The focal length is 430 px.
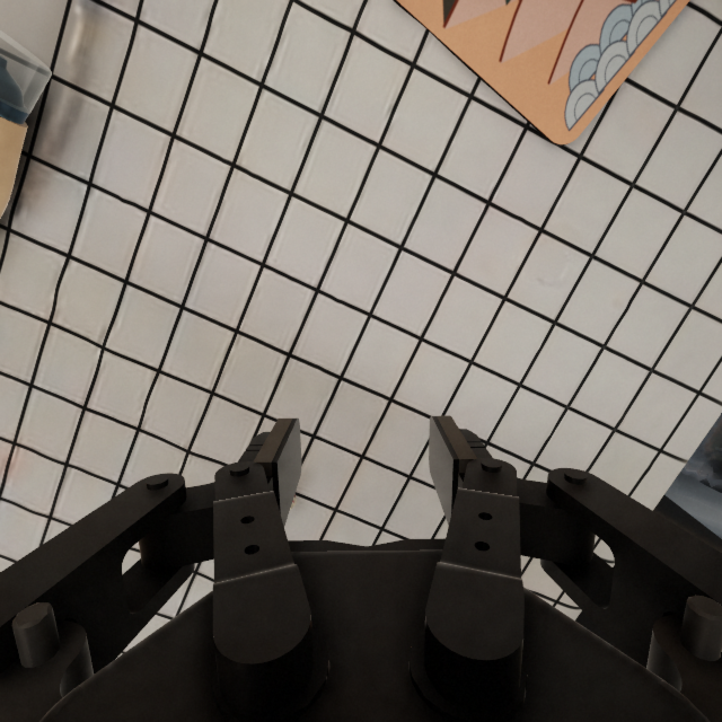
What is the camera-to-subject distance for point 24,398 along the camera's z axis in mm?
296

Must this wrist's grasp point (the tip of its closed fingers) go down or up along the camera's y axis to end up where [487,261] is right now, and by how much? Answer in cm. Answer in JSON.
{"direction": "up", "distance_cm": 9.5}

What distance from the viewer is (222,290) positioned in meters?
0.280

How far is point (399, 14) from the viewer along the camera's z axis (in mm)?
245

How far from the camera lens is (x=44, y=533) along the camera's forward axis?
0.322 m

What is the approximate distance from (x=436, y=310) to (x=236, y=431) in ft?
0.528

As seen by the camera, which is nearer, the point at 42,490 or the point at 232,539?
the point at 232,539

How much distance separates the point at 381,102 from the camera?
25.5cm

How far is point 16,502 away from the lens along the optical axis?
316 millimetres

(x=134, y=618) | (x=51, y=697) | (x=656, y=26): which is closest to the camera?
(x=51, y=697)

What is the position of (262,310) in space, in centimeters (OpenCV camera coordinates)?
(-6.5, -3.3, 28.3)

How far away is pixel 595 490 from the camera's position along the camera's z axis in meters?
0.098

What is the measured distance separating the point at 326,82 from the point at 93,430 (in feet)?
0.898

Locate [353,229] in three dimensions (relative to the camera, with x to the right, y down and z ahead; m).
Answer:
(-0.005, -0.083, 0.271)

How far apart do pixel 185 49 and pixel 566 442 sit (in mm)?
347

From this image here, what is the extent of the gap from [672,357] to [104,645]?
1.109ft

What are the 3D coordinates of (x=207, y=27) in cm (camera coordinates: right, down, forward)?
(-8.7, -18.9, 24.4)

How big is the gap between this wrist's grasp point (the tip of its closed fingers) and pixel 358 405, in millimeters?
149

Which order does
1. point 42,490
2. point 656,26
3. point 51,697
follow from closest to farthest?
point 51,697 < point 656,26 < point 42,490

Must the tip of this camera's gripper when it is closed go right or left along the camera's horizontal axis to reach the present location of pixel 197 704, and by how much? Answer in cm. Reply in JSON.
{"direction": "left", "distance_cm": 2.1}

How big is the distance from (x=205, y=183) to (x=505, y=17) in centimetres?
19.7

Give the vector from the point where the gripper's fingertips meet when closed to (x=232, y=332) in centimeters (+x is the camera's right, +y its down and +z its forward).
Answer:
(-8.6, -4.9, 13.6)

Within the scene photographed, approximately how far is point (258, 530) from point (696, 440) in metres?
0.348

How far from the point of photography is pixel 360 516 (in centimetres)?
32.1

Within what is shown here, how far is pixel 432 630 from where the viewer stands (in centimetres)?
5.2

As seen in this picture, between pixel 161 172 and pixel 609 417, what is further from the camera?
pixel 609 417
